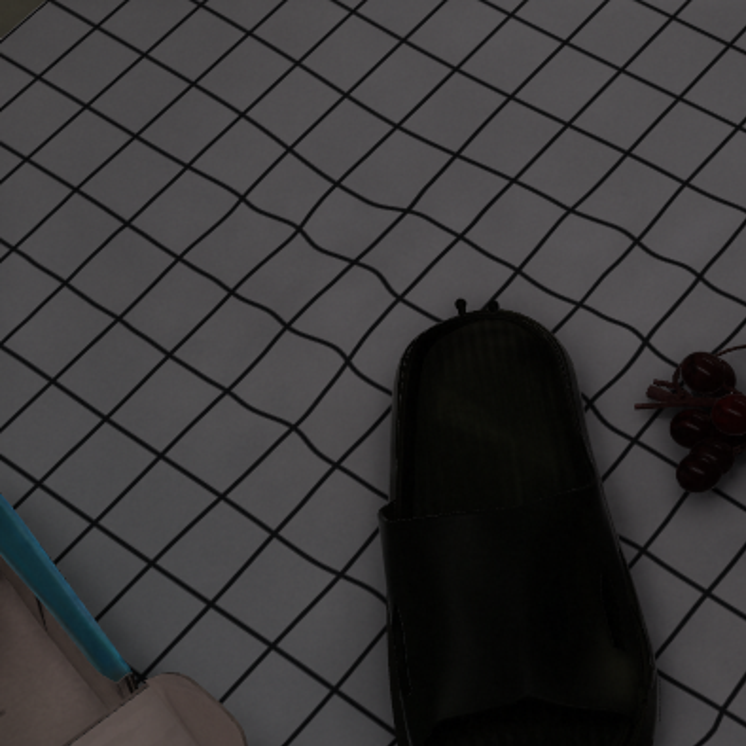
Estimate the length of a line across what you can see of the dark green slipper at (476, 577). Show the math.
True span ≈ 11.0 cm
Edges: (386, 589), (626, 559)
Apparent span = √((626 − 386)² + (589 − 559)²) = 242 px
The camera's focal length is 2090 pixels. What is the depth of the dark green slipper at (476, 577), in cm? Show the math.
Distance from the camera = focal length × true span / apparent span = 2090 × 11.0 / 242 = 95.0 cm
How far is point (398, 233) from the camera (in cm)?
108.5
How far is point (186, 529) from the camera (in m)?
0.994
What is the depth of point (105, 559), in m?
0.988
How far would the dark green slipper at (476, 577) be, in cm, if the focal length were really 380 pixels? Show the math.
Distance from the camera = focal length × true span / apparent span = 380 × 11.0 / 242 = 17.3 cm
